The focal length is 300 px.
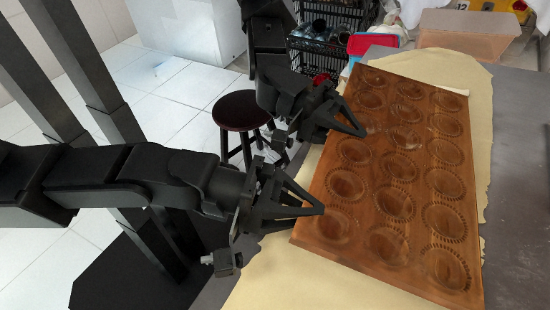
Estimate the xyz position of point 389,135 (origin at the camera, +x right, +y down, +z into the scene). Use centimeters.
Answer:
(18.1, -3.0, 46.8)

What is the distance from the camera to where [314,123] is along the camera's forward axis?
0.466 metres

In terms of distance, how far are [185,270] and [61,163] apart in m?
0.704

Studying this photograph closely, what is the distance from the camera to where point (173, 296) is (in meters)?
0.969

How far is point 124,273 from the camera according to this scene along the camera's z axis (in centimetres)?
103.5

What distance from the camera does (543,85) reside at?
62.8cm

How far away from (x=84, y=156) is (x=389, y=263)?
1.358ft

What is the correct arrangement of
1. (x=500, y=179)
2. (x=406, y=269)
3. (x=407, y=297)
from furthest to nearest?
(x=500, y=179) > (x=407, y=297) > (x=406, y=269)

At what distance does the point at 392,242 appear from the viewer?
0.362m

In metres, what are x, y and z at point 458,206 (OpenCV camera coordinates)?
(0.249, 0.069, 0.400)

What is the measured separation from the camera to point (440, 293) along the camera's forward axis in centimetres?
32.4

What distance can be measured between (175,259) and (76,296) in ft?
1.273

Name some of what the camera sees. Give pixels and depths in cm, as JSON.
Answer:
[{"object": "wooden mould board", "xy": [383, 183], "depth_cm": 41.0}, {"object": "stool", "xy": [235, 105], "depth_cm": 129.7}]

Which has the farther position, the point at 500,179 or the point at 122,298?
the point at 122,298

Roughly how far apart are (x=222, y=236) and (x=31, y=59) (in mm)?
820

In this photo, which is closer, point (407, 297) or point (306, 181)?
point (407, 297)

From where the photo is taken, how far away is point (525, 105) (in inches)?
23.20

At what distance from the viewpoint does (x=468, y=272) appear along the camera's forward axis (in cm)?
34.3
